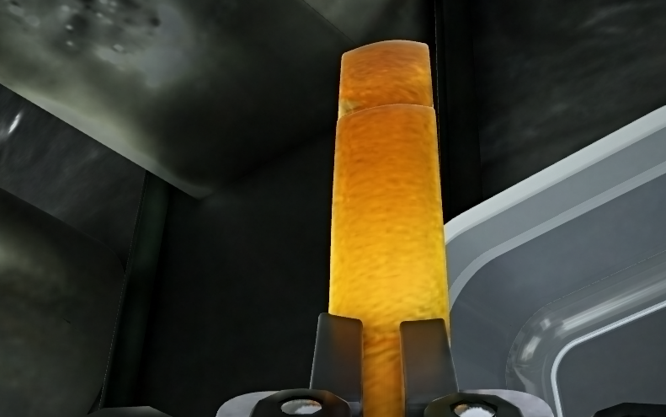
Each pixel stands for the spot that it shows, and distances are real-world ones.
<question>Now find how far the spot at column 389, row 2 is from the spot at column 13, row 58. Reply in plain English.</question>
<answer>Roughly 176mm in a straight line.</answer>
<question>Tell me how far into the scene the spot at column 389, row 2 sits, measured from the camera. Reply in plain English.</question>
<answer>Looks like 437mm.</answer>
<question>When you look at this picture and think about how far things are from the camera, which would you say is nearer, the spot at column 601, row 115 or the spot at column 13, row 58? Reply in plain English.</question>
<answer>The spot at column 601, row 115.</answer>
